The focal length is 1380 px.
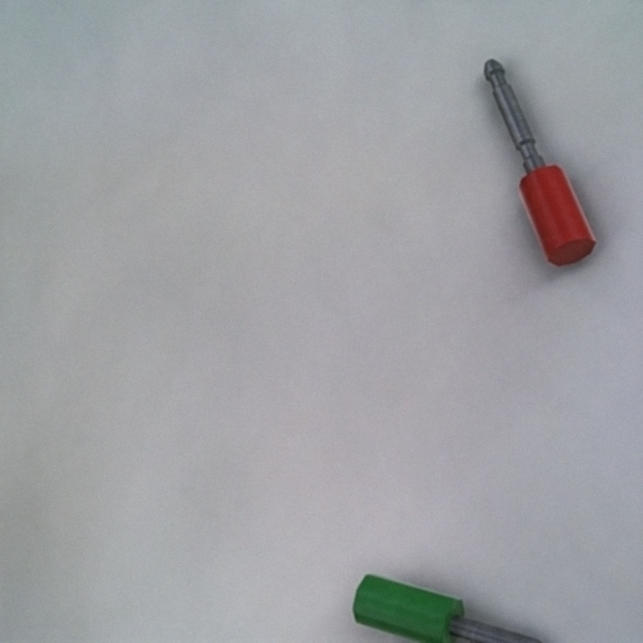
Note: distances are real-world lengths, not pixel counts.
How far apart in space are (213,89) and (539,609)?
210mm

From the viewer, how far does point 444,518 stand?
395 millimetres

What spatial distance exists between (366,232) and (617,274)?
86 millimetres

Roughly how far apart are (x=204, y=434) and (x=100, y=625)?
78 millimetres

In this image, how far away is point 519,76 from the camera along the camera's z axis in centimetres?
40.1

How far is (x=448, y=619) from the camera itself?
376 millimetres

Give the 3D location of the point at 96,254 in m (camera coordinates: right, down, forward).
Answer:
(-0.081, -0.024, 0.495)

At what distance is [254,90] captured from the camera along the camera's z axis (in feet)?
1.514

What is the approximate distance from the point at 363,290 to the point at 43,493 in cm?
15.1

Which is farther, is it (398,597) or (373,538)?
(373,538)

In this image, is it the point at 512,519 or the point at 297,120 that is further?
the point at 297,120

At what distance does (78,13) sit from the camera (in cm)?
52.0

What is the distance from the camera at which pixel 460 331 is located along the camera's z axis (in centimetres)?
40.0

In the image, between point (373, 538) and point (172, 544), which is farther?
point (172, 544)

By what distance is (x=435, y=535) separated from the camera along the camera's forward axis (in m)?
0.396

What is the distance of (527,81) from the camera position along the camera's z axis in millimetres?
399

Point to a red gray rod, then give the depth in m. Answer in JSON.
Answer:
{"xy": [563, 218], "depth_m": 0.370}

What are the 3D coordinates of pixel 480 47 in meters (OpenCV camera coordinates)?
(0.047, -0.082, 0.410)
